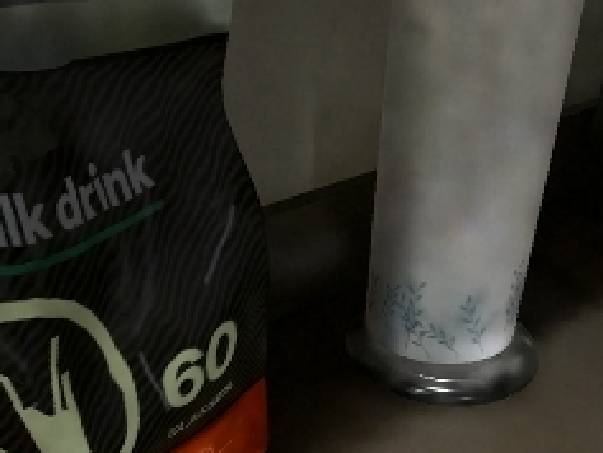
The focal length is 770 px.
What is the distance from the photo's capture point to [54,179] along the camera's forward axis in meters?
0.343

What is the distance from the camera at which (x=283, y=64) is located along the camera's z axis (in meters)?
0.620

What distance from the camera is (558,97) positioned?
0.522 m

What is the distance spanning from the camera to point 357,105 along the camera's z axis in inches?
27.22

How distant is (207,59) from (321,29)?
24.5 cm

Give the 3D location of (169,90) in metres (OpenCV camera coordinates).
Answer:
(-0.066, -0.067, 0.395)

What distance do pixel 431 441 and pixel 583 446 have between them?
0.360 ft

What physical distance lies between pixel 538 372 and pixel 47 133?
1.448 ft

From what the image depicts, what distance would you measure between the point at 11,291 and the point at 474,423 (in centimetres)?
36.5

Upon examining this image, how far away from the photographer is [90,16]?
362 millimetres

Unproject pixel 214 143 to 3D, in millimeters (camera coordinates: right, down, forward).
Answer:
(-45, -42, 413)

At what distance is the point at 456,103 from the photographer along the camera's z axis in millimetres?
503

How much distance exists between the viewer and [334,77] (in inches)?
26.04

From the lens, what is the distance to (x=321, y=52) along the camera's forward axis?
25.29 inches
